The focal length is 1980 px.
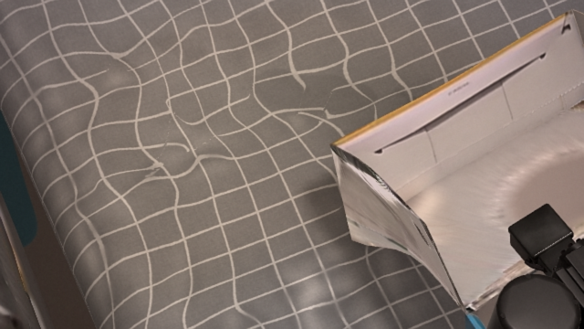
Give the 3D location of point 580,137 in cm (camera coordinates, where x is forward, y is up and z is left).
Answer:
(239.7, 3.3, -35.0)

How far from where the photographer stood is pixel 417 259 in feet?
7.44

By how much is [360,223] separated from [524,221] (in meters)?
0.46

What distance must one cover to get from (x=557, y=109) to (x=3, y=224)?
701 mm

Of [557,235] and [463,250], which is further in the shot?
[463,250]

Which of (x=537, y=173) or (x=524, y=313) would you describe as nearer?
(x=524, y=313)

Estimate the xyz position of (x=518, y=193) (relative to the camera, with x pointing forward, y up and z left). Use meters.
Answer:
(2.342, -0.034, -0.269)

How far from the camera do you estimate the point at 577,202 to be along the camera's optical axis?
7.490ft

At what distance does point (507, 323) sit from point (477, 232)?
56.8cm

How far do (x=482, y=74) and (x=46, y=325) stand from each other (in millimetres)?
619

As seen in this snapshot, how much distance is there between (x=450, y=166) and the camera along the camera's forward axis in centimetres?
240.1

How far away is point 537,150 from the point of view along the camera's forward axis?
240.4 centimetres

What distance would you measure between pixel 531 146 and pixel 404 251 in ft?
0.78

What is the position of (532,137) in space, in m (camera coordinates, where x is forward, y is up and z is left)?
(2.426, 0.033, -0.295)

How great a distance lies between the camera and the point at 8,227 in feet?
8.18

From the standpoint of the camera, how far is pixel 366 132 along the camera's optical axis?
233.3 centimetres

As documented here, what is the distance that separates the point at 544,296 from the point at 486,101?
67.8 centimetres

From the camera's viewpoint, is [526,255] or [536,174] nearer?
[526,255]

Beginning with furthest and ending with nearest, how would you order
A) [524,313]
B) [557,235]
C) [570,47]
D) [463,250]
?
[570,47] > [463,250] > [557,235] > [524,313]

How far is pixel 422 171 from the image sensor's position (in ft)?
7.82

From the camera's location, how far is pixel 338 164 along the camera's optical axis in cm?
231.7

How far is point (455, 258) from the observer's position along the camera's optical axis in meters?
2.25

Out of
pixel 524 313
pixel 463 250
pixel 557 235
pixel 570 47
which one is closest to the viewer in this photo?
pixel 524 313
